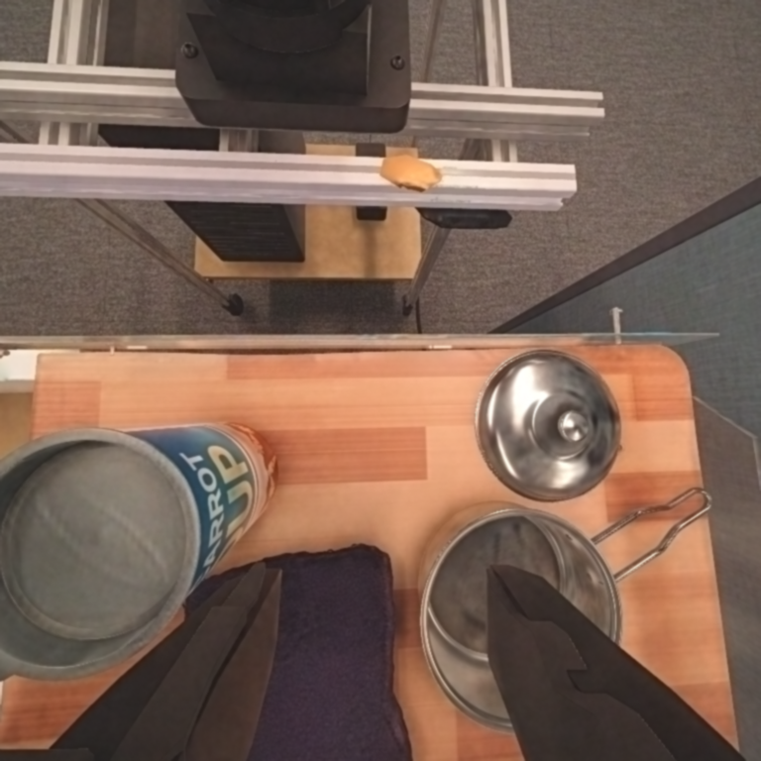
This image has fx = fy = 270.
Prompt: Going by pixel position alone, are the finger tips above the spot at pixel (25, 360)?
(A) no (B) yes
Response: A

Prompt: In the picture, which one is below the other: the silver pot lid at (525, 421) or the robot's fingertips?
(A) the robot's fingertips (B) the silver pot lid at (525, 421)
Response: A

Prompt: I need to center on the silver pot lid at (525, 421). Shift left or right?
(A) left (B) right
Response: B

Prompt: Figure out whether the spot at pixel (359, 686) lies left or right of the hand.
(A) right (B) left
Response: B

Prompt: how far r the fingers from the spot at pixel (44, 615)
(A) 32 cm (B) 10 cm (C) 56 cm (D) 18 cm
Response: B

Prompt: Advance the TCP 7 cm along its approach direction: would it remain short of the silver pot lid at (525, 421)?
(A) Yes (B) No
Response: A

